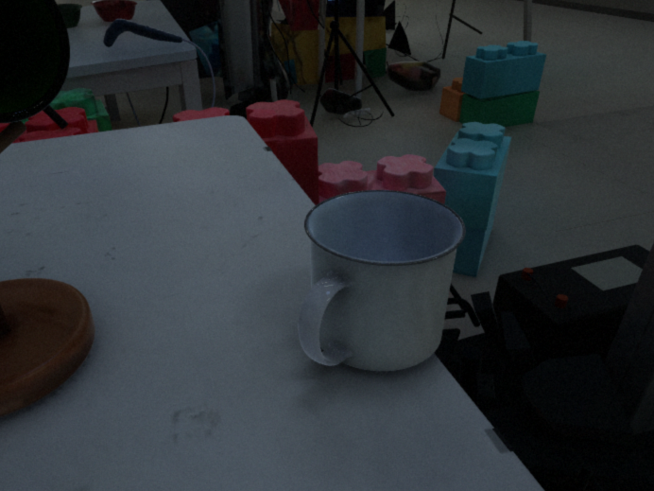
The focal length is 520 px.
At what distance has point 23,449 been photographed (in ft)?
1.02

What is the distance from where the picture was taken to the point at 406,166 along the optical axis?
47.09 inches

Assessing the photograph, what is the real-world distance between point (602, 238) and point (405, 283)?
1474mm

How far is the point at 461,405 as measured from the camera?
0.35m

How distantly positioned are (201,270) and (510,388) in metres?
0.70

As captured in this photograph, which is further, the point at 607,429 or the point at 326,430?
the point at 607,429

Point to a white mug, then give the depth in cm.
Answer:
(358,321), 35.2 cm

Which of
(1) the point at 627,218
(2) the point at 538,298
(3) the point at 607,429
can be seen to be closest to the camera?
(3) the point at 607,429

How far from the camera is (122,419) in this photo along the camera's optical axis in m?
0.33

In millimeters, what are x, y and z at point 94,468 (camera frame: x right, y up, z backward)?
(-143, -137, -301)

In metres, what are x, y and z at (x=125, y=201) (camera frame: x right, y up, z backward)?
(-0.248, 0.054, -0.622)

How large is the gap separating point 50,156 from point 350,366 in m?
0.61

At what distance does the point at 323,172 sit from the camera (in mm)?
1181

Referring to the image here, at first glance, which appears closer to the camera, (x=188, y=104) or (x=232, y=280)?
(x=232, y=280)

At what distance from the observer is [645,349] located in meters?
0.78

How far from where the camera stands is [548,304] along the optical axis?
3.076 feet

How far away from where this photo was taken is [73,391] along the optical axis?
1.164 feet

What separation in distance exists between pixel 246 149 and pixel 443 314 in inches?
18.80
